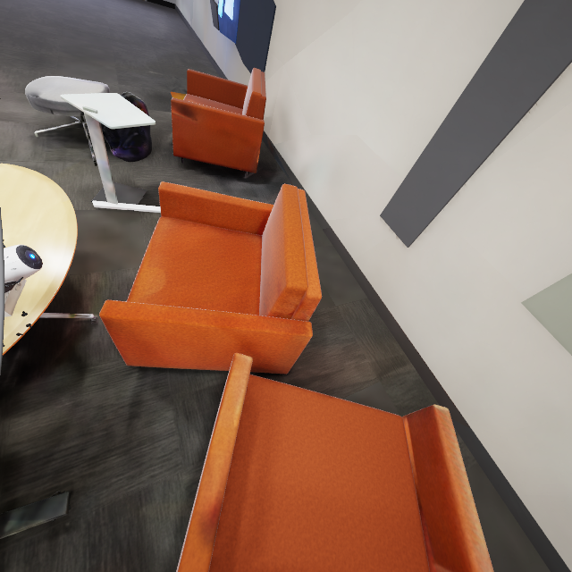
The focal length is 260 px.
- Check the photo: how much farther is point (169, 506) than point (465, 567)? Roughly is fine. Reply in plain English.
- Point (169, 506) sits deeper in the scene than point (465, 567), by 33 centimetres.
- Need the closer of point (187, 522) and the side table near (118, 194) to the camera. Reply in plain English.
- For point (187, 522) versus the side table near (118, 194), closer to the camera is point (187, 522).
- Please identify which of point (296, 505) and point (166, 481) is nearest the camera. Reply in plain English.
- The nearer to the camera, of point (296, 505) and point (166, 481), is point (296, 505).
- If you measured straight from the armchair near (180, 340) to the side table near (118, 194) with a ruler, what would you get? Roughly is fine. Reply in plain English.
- Measured point to point, the armchair near (180, 340) and the side table near (118, 194) are 170 centimetres apart.
